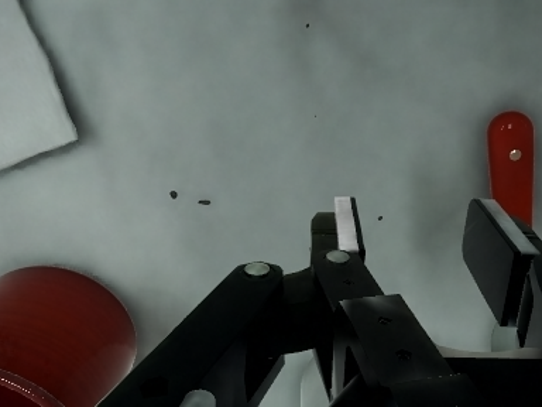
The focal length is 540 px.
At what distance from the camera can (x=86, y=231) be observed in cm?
25.1

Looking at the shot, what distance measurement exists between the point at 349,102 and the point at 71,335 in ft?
0.486

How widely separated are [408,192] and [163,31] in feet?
0.401

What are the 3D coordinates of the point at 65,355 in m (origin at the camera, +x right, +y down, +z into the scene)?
(-0.080, 0.059, 0.213)

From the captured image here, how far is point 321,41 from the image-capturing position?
0.210 m

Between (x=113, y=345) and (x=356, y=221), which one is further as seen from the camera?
(x=113, y=345)

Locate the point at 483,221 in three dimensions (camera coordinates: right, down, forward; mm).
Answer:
(60, 5, 148)

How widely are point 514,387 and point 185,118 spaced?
0.563 ft

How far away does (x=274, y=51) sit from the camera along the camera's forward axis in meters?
0.213

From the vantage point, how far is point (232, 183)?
237 millimetres

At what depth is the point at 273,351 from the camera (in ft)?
0.391

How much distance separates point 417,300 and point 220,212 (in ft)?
0.339

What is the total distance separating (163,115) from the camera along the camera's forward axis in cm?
22.6

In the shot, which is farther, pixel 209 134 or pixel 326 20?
pixel 209 134

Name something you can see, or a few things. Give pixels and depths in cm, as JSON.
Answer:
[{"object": "red handled knife", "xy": [514, 153], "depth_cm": 21.1}]

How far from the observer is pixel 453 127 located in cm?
22.1

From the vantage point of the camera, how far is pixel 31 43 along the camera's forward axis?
0.211 m
